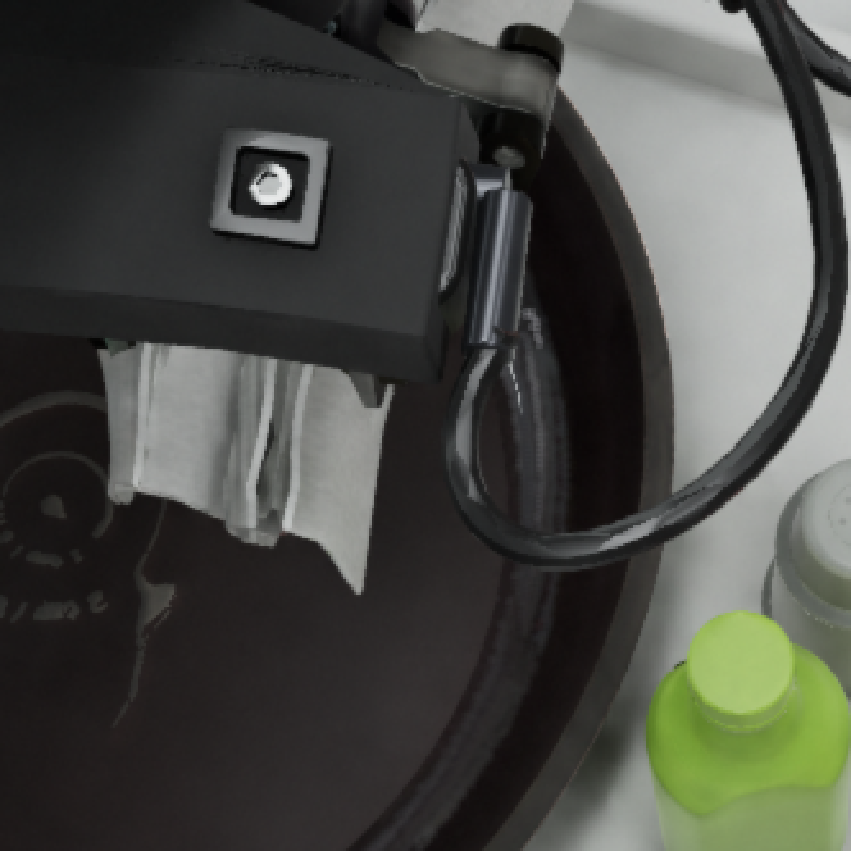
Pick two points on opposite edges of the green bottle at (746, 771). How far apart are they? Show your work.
True size ≈ 4.2 cm
Endpoints: (653, 787), (850, 754)
Size in pixels = √((850 − 653)² + (787 − 754)²) = 200 px
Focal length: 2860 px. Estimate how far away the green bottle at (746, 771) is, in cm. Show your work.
Depth = focal length × true size ÷ size in pixels = 2860 × 4.2 ÷ 200 = 60.1 cm
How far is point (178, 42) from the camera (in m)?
0.397
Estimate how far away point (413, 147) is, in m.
0.388
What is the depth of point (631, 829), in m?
0.672
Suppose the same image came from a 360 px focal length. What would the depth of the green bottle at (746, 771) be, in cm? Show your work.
Depth = focal length × true size ÷ size in pixels = 360 × 4.2 ÷ 200 = 7.6 cm
